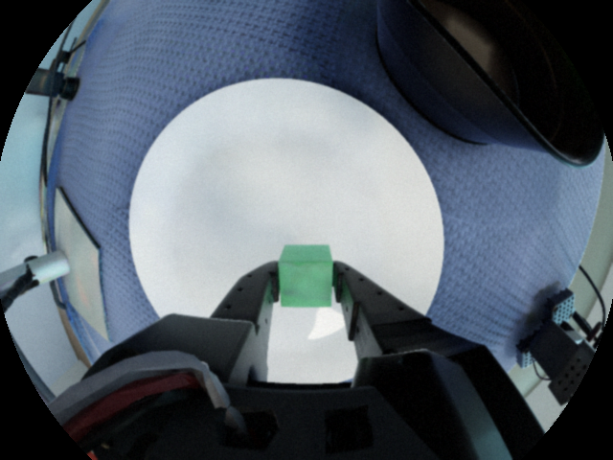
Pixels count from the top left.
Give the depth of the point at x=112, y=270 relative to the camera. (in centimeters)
Around 18.4cm.
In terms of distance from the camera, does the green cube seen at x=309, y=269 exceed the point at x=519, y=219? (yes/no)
no
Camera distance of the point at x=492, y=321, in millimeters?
Close to 146mm.
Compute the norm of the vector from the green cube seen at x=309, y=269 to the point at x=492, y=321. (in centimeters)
Around 21.3cm, point to point.
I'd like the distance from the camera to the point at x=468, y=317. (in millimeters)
Estimated at 148mm.
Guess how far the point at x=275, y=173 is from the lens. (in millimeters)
It's about 137mm away.
